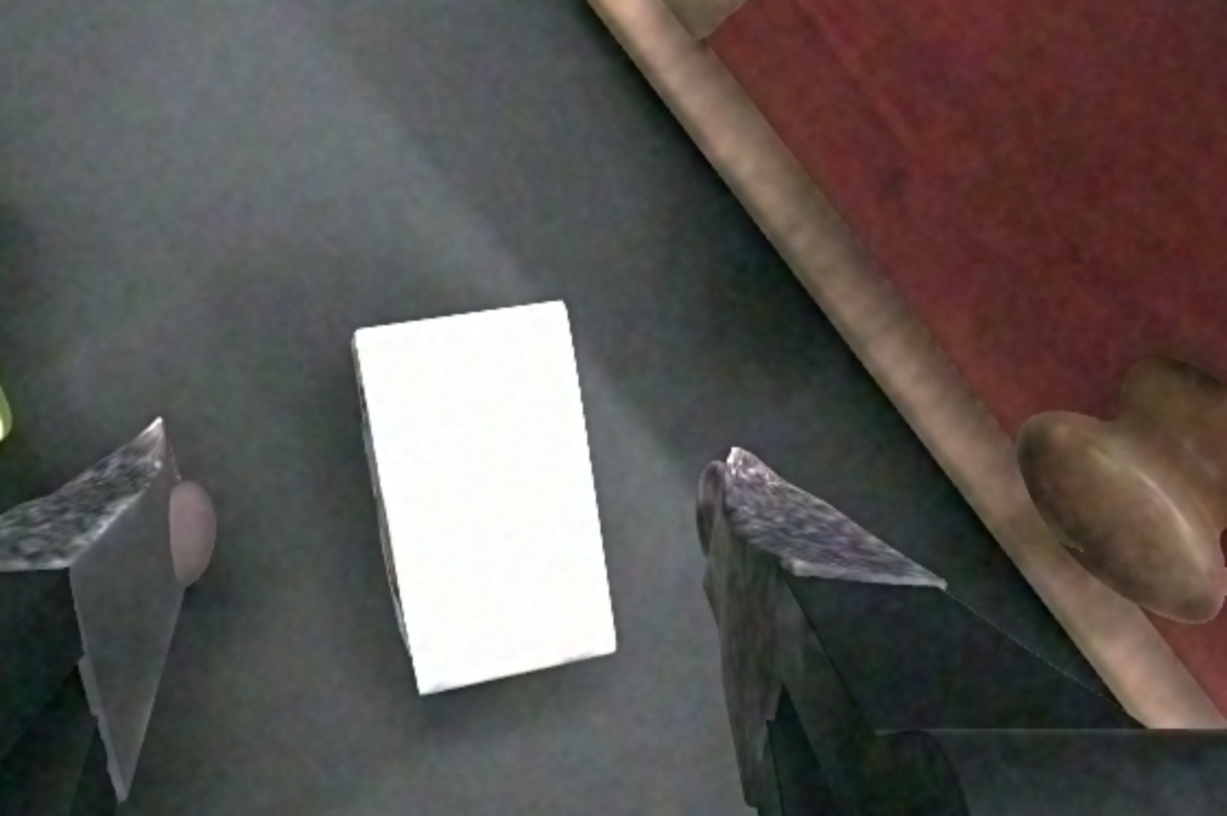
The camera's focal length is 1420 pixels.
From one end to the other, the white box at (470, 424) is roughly 3.6 centimeters.
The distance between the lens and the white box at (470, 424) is 13.9 centimeters.
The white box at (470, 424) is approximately 2.3 centimeters in width.
